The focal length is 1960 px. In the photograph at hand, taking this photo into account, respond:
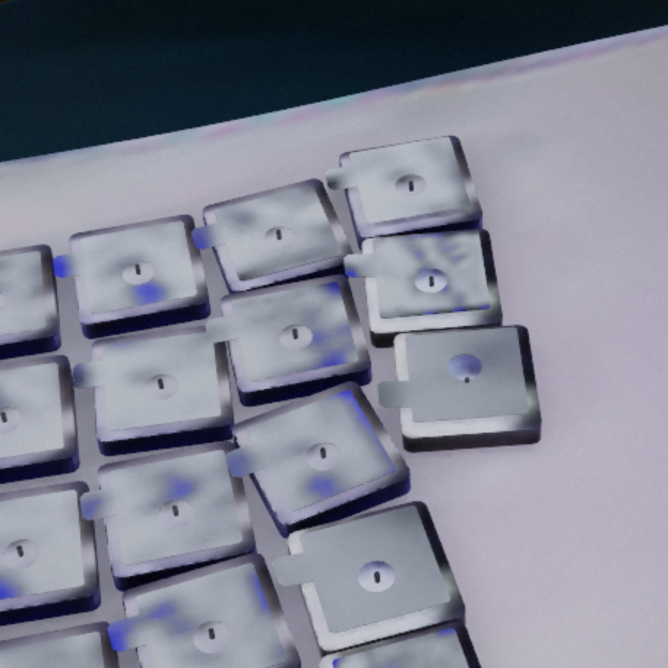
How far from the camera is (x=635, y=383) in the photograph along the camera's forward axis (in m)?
0.304

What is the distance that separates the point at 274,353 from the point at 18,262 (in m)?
0.048

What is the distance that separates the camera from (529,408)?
0.968 feet

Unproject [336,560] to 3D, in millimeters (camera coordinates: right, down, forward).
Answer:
(0, 32, 277)

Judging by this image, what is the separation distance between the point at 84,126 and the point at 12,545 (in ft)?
0.460

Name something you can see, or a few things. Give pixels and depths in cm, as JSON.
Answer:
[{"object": "pale grey square tile", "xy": [456, 217], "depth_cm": 32.3}, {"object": "whitish-grey square tile", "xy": [34, 540], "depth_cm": 28.4}]

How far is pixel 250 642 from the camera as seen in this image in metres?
0.270

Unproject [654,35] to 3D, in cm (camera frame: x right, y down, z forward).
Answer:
(5.9, -5.5, 35.8)

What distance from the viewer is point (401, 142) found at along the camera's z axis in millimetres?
343

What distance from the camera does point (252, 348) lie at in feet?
1.004

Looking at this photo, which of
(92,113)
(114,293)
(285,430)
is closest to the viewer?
(285,430)

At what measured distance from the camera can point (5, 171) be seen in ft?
1.129

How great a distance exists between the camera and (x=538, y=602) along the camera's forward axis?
27.8cm

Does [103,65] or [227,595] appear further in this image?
[103,65]

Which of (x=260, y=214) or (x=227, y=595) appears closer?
(x=227, y=595)

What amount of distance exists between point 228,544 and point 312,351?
3.8 cm

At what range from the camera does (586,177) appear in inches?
13.17

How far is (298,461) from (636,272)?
68 millimetres
